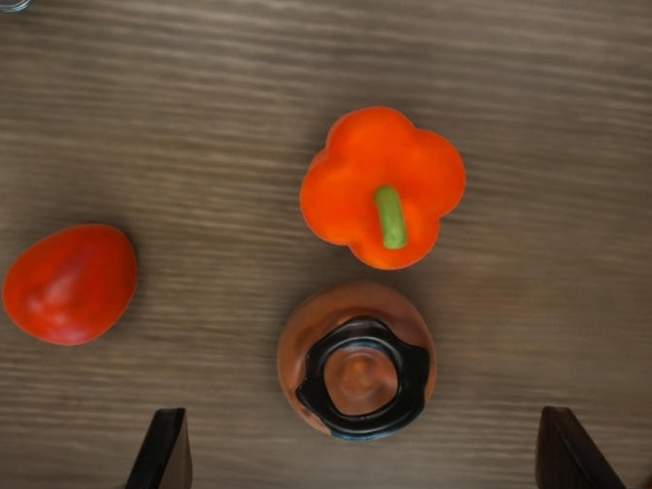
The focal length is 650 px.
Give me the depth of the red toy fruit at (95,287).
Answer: roughly 22.6 centimetres
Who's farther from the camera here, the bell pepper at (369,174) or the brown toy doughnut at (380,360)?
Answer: the brown toy doughnut
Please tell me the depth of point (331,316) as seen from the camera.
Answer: roughly 23.9 centimetres
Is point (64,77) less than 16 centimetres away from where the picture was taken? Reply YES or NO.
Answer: NO
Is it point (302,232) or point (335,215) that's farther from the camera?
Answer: point (302,232)
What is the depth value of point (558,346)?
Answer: roughly 26.8 centimetres
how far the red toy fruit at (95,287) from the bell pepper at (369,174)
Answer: roughly 10.6 centimetres
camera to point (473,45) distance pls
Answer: roughly 23.5 centimetres
